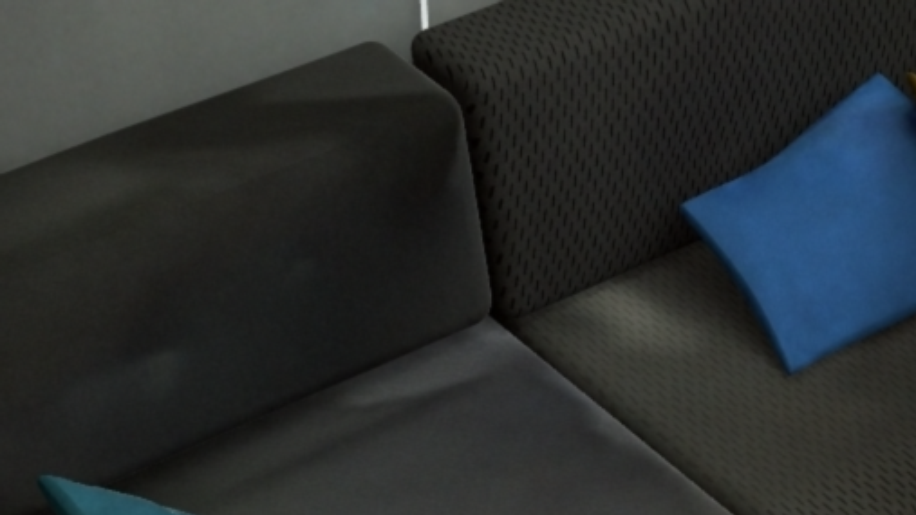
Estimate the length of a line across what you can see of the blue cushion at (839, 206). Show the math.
Real size ~ 24.1 cm
Edges: (795, 139), (911, 316)
Size in pixels = sqrt((911 - 795)**2 + (316 - 139)**2) = 212 px
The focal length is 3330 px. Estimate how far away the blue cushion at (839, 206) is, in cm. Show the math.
Distance from the camera = focal length * real size / size in pixels = 3330 * 24.1 / 212 = 378.6 cm
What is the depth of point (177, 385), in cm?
333.3
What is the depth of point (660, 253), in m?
3.655
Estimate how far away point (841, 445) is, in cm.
341.5
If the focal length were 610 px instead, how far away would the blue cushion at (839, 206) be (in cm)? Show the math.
Distance from the camera = focal length * real size / size in pixels = 610 * 24.1 / 212 = 69.3 cm
